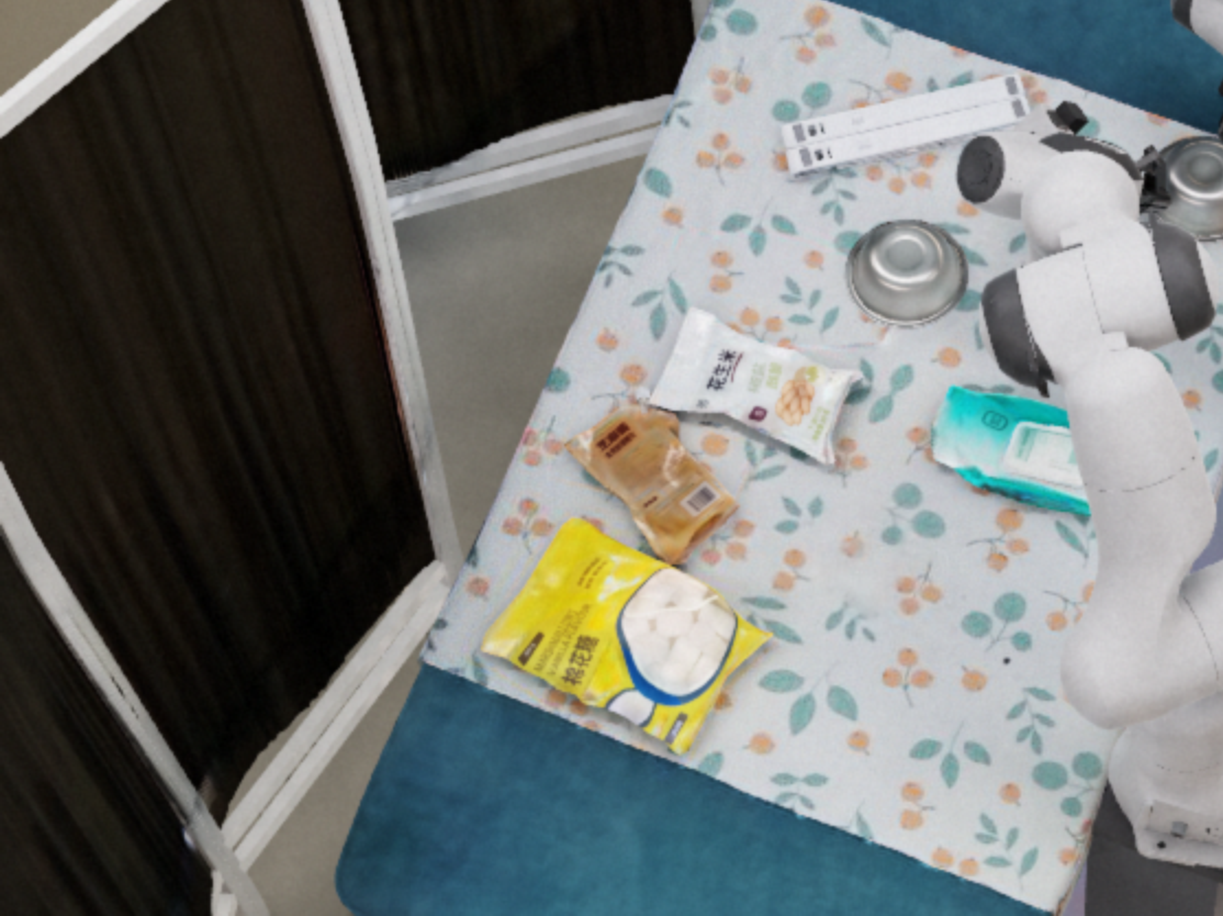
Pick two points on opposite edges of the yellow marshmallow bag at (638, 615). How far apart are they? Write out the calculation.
Physical size ~ 16.4 cm
Opposite edges: (592, 704), (665, 564)
Apparent size = sqrt((665 - 592)**2 + (704 - 564)**2) = 158 px
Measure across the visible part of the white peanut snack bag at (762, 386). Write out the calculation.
Physical size ~ 19.0 cm
Opposite edges: (671, 355), (838, 413)
Apparent size = sqrt((838 - 671)**2 + (413 - 355)**2) = 177 px
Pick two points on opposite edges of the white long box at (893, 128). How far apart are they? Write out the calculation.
Physical size ~ 26.7 cm
Opposite edges: (786, 153), (1027, 99)
Apparent size = sqrt((1027 - 786)**2 + (153 - 99)**2) = 247 px
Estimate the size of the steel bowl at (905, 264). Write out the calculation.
Physical size ~ 13.0 cm
Opposite edges: (845, 274), (968, 274)
Apparent size = 968 - 845 = 123 px
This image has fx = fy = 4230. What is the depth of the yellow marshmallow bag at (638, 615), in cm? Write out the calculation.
Distance from the camera = focal length * physical size / apparent size = 4230 * 16.4 / 158 = 439.1 cm
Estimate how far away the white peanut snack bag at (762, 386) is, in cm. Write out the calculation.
Distance from the camera = focal length * physical size / apparent size = 4230 * 19.0 / 177 = 454.1 cm
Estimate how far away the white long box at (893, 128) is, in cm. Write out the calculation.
Distance from the camera = focal length * physical size / apparent size = 4230 * 26.7 / 247 = 457.3 cm
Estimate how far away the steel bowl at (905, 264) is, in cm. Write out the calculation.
Distance from the camera = focal length * physical size / apparent size = 4230 * 13.0 / 123 = 447.1 cm
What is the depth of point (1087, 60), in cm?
461.4
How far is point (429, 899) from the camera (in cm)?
420.9
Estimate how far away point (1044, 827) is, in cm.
421.6
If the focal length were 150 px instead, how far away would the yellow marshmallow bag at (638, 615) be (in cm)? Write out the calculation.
Distance from the camera = focal length * physical size / apparent size = 150 * 16.4 / 158 = 15.6 cm
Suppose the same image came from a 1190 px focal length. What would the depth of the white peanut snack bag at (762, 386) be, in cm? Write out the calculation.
Distance from the camera = focal length * physical size / apparent size = 1190 * 19.0 / 177 = 127.7 cm
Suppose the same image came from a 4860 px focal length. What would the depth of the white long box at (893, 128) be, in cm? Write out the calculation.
Distance from the camera = focal length * physical size / apparent size = 4860 * 26.7 / 247 = 525.4 cm
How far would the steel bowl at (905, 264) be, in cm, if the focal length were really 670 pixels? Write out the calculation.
Distance from the camera = focal length * physical size / apparent size = 670 * 13.0 / 123 = 70.8 cm
